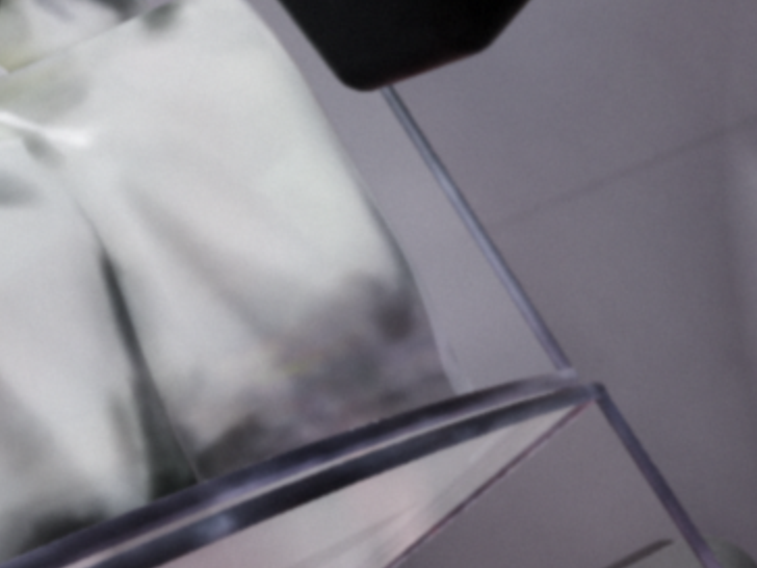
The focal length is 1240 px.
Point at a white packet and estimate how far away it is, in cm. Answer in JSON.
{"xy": [223, 196], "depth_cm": 27.2}
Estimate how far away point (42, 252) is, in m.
0.257
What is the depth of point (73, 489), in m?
0.233
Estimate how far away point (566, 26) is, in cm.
139.0
